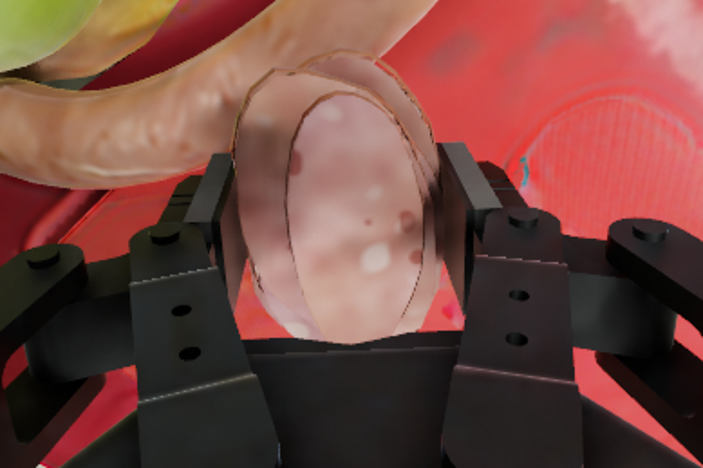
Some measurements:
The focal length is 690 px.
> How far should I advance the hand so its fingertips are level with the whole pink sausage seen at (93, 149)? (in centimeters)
Approx. 4.6 centimeters.
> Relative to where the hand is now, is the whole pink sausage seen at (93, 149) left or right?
That's left.
